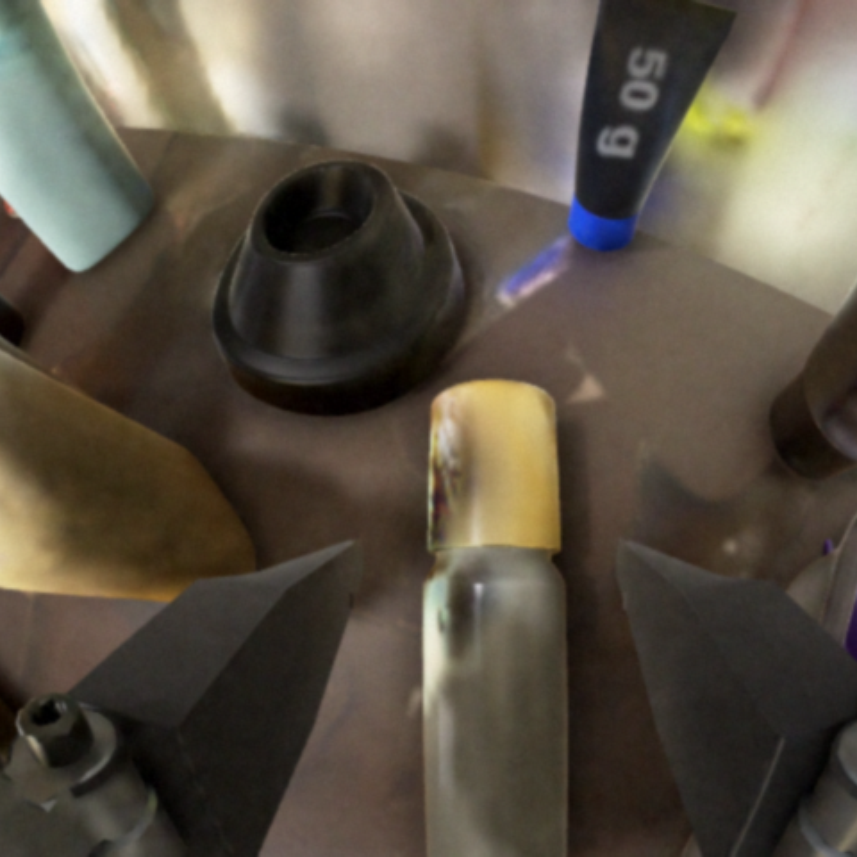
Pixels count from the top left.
How far do I need to slide sideways to line up with the black squeeze tube at <663, 70>? [centimeters]

Right by 4.2 centimeters

Relative to the gripper's current aim, how far over and up or down is the spot at <368, 556>? [centimeters]

Left by 3.2 centimeters, down by 2.0 centimeters

How much does the wrist need to advance for the fingertips to be even with the black squeeze tube at <663, 70>? [centimeters]

~3.2 centimeters

Should you shift left or right to be lined up with the spot at <6, 183>?

Left

how far is the spot at <175, 457> away from the gripper tips
[centimeters]

~8.8 centimeters

how far till the fingertips are even with the spot at <368, 556>
[centimeters]

~4.2 centimeters

